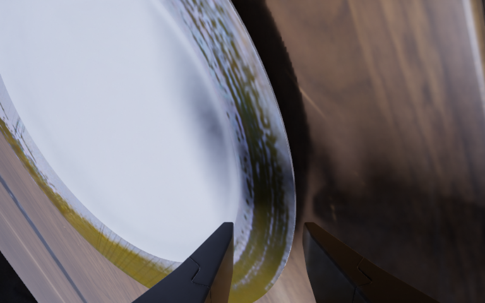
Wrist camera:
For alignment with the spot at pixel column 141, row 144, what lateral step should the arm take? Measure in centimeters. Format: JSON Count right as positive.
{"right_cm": -6.7}
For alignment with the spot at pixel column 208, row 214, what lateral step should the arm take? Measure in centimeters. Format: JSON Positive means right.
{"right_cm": -2.9}
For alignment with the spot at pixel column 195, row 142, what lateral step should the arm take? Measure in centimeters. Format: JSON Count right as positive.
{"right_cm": -3.3}
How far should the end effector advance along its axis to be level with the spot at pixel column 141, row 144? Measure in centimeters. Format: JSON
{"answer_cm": 6.8}
